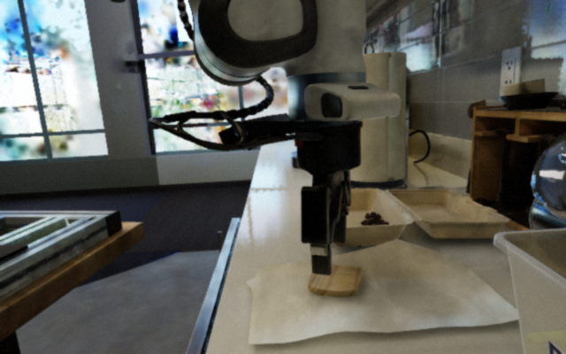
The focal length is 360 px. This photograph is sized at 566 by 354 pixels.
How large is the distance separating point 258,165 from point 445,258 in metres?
0.94

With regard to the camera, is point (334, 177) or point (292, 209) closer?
point (334, 177)

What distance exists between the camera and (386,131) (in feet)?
2.59

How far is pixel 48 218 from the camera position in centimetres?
63.7

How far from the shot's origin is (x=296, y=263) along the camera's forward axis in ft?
1.67

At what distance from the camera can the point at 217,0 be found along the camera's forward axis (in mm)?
317

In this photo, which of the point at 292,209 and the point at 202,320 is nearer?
the point at 202,320

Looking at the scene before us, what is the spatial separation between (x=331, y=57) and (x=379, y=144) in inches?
18.49

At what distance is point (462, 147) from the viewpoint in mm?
985

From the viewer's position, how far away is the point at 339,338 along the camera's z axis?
355 mm

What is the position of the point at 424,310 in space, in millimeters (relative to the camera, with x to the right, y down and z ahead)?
(153, 144, 389)

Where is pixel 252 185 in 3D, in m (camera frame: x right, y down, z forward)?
(-0.088, 0.024, 1.044)

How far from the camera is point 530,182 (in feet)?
2.08

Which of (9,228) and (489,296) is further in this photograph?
(9,228)

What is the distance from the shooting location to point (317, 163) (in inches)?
15.24

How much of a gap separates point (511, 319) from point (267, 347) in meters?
0.24

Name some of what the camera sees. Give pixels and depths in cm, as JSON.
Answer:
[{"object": "wooden block", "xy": [342, 280], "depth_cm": 44.4}, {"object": "white rectangular sheet", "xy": [430, 291], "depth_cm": 42.8}, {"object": "black round container", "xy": [516, 101], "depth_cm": 57.2}]

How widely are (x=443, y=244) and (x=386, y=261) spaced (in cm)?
13.5
